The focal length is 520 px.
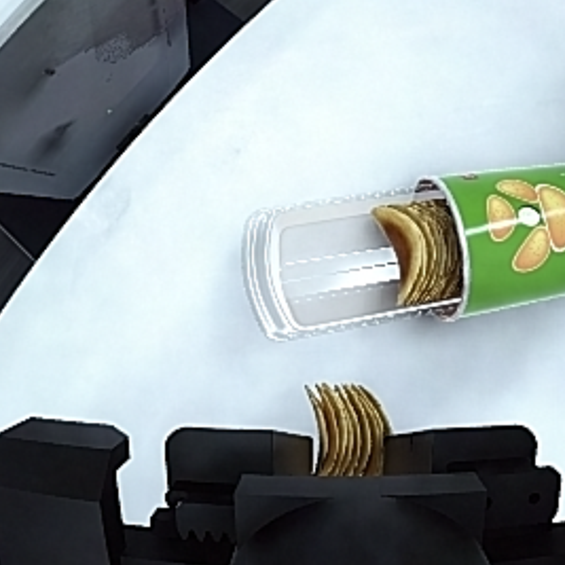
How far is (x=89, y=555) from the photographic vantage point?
0.10m

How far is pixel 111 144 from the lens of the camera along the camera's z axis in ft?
2.41

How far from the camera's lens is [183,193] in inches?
10.38

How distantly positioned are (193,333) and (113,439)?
5.91 inches

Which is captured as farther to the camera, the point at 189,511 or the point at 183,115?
the point at 183,115

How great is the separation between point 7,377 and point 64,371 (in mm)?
37

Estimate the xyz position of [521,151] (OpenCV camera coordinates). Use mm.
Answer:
(136, -76, 269)

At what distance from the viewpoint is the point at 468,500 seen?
0.288 ft

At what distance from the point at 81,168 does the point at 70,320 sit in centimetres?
50.7

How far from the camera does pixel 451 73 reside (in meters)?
0.27

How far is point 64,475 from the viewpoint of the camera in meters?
0.10

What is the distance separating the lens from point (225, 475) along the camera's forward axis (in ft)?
0.42

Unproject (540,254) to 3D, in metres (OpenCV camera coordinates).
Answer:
(0.110, -0.012, 0.202)

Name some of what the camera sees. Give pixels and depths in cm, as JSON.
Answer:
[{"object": "stacked crisps", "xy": [354, 430], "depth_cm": 18.4}, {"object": "transparent container", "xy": [350, 229], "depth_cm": 25.7}]

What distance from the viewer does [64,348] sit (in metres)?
0.26

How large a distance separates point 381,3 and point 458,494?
10.53 inches
